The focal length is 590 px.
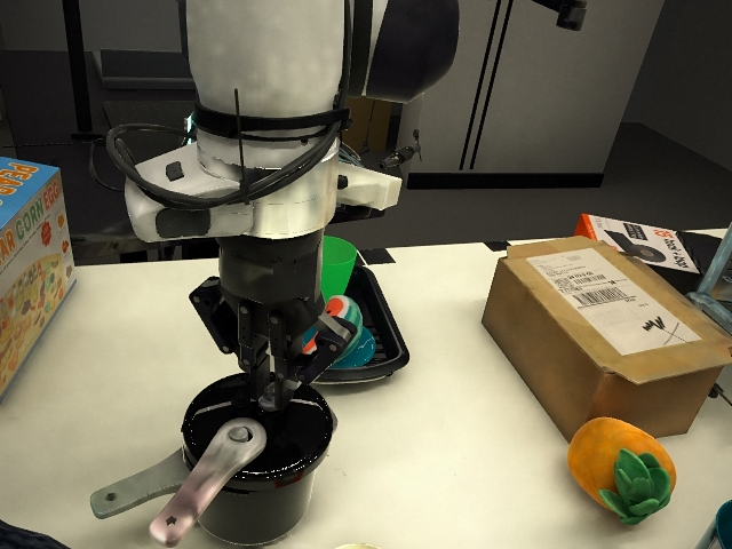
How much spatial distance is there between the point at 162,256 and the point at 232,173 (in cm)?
63.8

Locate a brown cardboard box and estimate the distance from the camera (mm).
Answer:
(587, 367), 606 mm

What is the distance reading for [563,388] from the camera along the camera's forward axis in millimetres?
648

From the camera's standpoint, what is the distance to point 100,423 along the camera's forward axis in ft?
1.92

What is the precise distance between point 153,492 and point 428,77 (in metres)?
0.36

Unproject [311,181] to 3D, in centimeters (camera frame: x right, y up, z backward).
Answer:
(-3.2, 5.5, -34.5)

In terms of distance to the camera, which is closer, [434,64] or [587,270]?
[434,64]

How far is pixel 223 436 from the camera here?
1.500 feet

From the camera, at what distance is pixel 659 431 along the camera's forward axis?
26.21 inches

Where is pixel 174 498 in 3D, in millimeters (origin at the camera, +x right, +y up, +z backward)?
(-133, -155, -409)

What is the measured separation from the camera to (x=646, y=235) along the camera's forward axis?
1028 millimetres

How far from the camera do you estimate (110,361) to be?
26.04 inches

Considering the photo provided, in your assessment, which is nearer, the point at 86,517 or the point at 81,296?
the point at 86,517

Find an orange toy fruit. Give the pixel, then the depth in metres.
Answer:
(617, 446), 0.547 metres

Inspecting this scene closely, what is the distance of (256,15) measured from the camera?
284 millimetres

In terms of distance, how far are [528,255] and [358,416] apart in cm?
31.3

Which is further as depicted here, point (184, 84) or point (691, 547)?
point (184, 84)

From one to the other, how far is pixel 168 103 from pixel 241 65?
1241mm

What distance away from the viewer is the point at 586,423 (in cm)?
59.6

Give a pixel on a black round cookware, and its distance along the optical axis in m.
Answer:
(227, 452), 0.443 m
